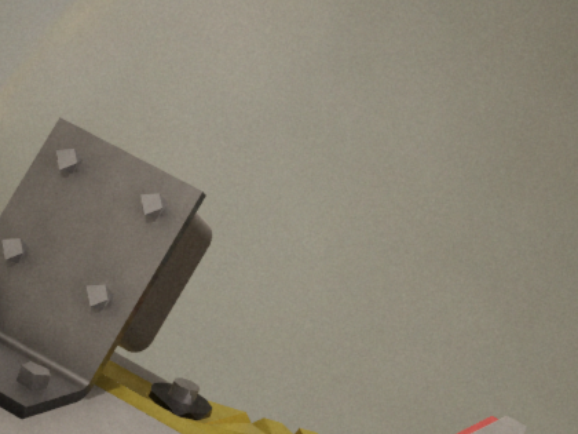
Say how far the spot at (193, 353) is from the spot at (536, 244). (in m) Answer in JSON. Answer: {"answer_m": 0.184}
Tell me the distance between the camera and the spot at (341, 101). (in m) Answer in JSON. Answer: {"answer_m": 1.138}
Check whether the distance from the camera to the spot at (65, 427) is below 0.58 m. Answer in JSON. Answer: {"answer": true}
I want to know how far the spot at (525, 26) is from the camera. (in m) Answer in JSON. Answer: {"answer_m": 1.152}
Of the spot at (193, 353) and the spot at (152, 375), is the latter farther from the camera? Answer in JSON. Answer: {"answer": false}
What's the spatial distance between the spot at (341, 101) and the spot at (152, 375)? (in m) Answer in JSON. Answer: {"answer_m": 0.777}
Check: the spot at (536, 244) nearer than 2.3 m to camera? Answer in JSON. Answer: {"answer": true}
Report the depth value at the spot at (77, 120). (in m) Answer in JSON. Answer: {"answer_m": 1.137}
